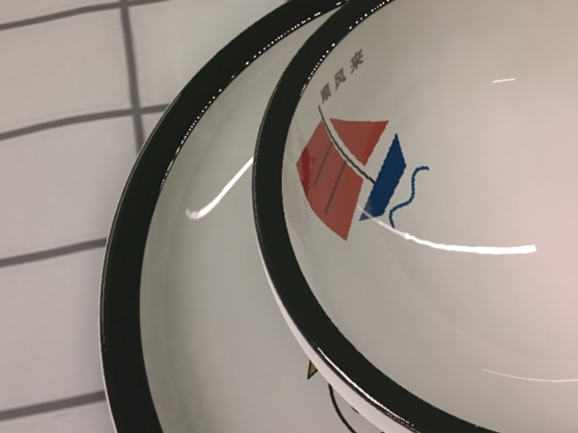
Operator: Tell me the distance from the camera to the white bowl at <528, 173>. In centimeters, please. Leave out the unit.
Robot: 22.0
Operator: Tell me the distance from the viewpoint to pixel <512, 217>. In centimeters, please. Leave out the unit.
Robot: 21.8
Operator: From this vantage point, how far off is pixel <300, 161>, in centimeters? Leave out the unit.
Robot: 19.1
